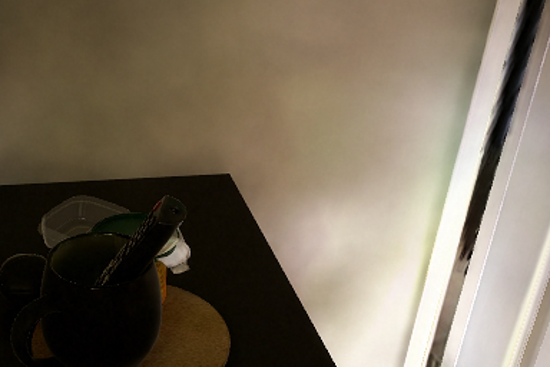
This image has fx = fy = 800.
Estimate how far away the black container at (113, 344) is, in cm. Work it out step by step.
Physical size ~ 10.4 cm
Edges: (40, 295), (161, 317)
Size in pixels = sqrt((161 - 40)**2 + (317 - 295)**2) = 123 px
Distance from the camera = focal length * physical size / size in pixels = 800 * 10.4 / 123 = 67.6 cm
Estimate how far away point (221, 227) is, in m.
0.970
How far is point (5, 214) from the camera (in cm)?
94.7
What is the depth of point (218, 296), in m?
0.850
